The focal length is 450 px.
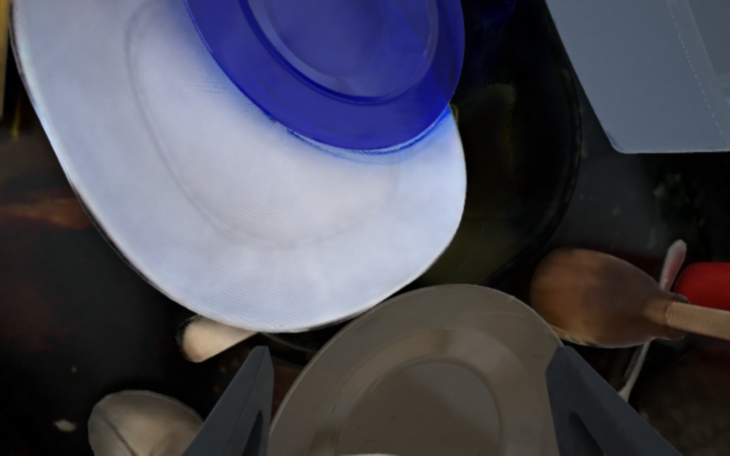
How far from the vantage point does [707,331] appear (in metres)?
0.217

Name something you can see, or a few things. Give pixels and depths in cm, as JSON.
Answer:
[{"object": "brown utensil", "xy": [594, 283], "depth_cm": 26.4}]

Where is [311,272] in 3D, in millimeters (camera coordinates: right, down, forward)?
(-29, 24, 244)

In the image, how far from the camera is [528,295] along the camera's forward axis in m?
0.302

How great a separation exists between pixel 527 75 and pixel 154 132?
0.257m

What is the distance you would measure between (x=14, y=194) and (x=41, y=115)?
0.130ft

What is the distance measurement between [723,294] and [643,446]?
313mm

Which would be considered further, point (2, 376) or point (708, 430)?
point (708, 430)

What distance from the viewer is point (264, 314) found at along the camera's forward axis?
0.696ft

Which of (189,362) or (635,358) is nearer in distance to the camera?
(189,362)

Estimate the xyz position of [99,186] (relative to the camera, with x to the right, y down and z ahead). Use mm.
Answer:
(-111, -17, 187)

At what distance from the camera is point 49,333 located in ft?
0.656

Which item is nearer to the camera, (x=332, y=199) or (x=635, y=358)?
(x=332, y=199)

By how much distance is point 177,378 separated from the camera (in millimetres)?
221

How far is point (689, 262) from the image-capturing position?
36.3 cm

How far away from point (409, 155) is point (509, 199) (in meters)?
0.094

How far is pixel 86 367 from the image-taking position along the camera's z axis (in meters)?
0.206

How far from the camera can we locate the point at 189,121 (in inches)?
9.30
